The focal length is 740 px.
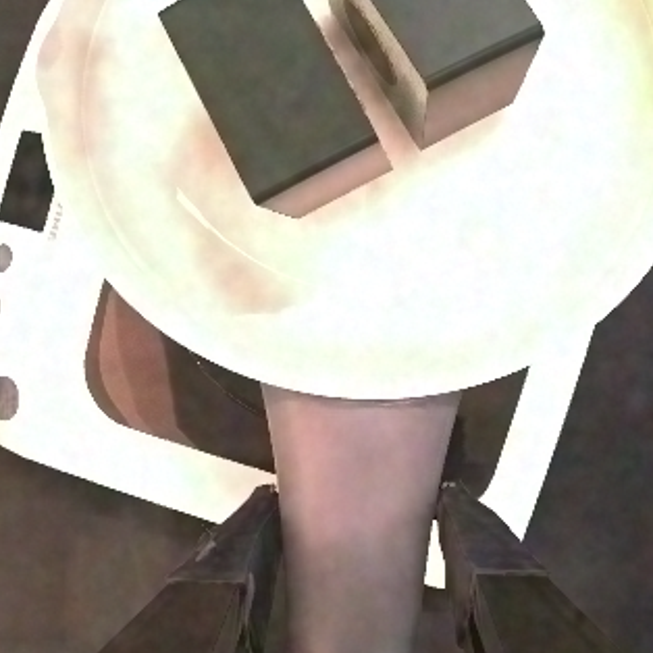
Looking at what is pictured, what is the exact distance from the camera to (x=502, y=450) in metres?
0.189

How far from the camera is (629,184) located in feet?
0.434

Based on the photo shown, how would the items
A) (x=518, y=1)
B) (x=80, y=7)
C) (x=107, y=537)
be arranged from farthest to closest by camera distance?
(x=107, y=537) → (x=80, y=7) → (x=518, y=1)

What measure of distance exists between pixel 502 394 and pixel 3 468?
0.166 m

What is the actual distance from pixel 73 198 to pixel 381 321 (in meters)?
0.062

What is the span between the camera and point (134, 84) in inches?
5.65

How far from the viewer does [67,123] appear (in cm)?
13.0

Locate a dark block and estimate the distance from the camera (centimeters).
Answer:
(389, 1), 10.6 centimeters

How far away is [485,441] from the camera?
0.189 m

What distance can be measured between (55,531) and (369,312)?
0.500ft

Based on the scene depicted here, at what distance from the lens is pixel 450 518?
0.389 ft

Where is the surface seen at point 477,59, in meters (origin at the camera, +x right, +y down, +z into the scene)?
(0.022, -0.040, 0.105)

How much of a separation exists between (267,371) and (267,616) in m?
0.044

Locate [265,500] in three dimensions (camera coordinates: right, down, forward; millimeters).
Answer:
(-11, 31, 128)

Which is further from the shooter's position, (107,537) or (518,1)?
(107,537)

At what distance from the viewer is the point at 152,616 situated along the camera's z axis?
99 mm

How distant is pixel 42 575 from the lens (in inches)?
9.20
